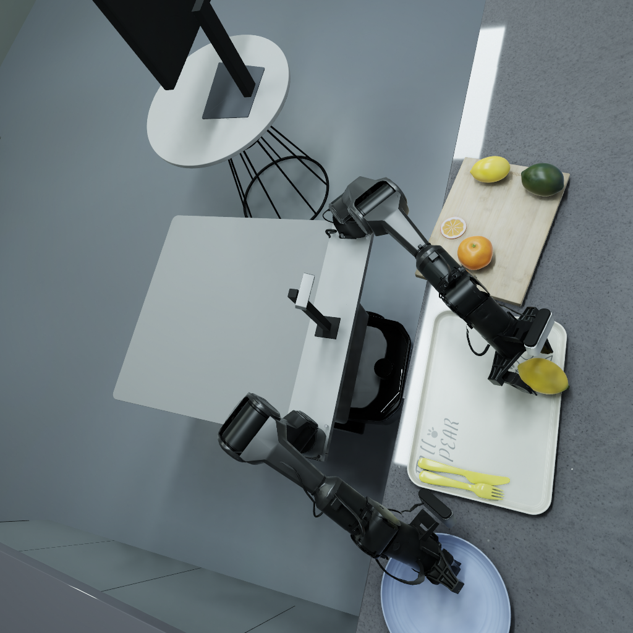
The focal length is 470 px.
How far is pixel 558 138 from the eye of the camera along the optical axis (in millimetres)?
1084

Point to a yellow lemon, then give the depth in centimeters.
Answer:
(541, 376), 86.6 centimeters

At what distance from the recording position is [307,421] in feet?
3.30

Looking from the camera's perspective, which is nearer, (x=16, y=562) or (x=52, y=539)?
(x=16, y=562)

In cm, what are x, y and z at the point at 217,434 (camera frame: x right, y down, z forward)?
(-16.4, 19.4, 78.1)

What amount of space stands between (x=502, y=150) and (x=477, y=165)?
11.9 centimetres

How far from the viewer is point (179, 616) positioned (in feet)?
4.24

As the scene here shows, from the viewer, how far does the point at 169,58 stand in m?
1.33

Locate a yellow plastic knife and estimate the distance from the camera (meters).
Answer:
(430, 464), 0.928 meters

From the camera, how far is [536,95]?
1.14 m

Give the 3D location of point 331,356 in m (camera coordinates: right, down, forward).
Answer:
(0.038, 0.103, 1.201)

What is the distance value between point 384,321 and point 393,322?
0.03 meters

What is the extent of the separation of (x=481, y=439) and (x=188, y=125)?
4.857 ft

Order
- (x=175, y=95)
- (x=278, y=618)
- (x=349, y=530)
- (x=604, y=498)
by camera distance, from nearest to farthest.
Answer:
(x=349, y=530)
(x=604, y=498)
(x=278, y=618)
(x=175, y=95)

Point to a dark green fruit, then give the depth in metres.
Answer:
(541, 180), 0.987 metres

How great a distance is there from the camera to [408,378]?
3.322 ft

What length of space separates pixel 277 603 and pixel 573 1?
1.96m

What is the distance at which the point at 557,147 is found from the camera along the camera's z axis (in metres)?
1.08

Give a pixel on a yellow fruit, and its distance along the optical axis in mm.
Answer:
[496,169], 1038 mm

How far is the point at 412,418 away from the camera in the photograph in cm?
98.1

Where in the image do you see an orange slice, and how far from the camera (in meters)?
(450, 227), 1.077 meters

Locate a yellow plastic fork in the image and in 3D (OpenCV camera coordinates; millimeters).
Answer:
(484,489), at (312, 321, 877)

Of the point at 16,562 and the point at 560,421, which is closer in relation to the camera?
the point at 560,421
